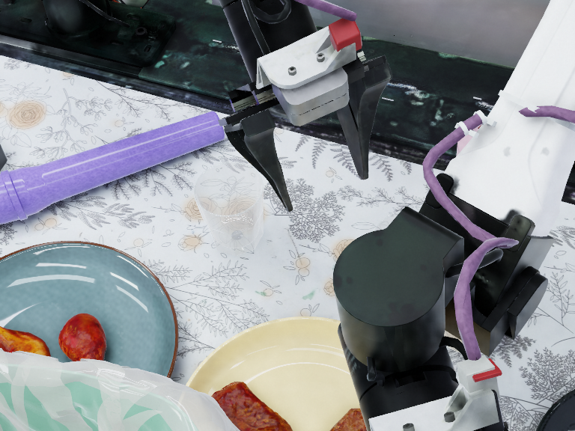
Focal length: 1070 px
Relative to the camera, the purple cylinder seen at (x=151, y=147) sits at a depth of 100 centimeters.
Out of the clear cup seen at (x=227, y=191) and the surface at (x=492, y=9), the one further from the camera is the surface at (x=492, y=9).
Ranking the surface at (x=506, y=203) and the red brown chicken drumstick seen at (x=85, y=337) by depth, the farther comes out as the red brown chicken drumstick seen at (x=85, y=337).
